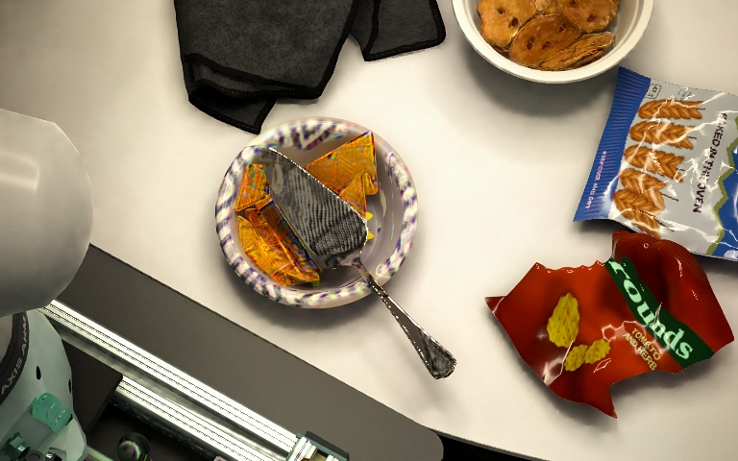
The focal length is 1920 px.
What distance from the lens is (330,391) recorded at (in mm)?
1324

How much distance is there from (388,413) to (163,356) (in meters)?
0.161

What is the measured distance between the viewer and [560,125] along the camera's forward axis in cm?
149.7

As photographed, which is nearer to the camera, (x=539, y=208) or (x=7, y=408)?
(x=7, y=408)

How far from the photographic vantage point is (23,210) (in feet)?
3.021

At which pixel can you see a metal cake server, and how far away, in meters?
(301,203), 1.436 meters

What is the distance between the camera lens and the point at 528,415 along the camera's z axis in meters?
1.415

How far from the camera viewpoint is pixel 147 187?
148.1 cm

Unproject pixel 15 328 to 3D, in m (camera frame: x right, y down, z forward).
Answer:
(-0.211, 0.059, 1.151)

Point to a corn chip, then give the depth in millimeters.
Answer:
(338, 173), 1454 millimeters

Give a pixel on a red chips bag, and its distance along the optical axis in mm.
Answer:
(587, 345), 1407 mm

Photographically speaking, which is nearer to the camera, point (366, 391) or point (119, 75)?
point (366, 391)

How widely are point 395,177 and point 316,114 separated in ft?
0.319

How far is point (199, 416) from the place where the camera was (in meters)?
1.293

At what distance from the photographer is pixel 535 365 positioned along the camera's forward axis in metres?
1.411

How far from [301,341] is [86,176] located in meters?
0.489

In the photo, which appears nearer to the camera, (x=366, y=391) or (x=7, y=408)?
(x=7, y=408)

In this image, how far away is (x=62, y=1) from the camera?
5.046 feet

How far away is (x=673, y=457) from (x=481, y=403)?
14.4cm

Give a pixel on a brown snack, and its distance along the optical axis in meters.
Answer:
(550,34), 1.494 meters

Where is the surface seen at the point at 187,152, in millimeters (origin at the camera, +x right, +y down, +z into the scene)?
(-140, -61, 1491)
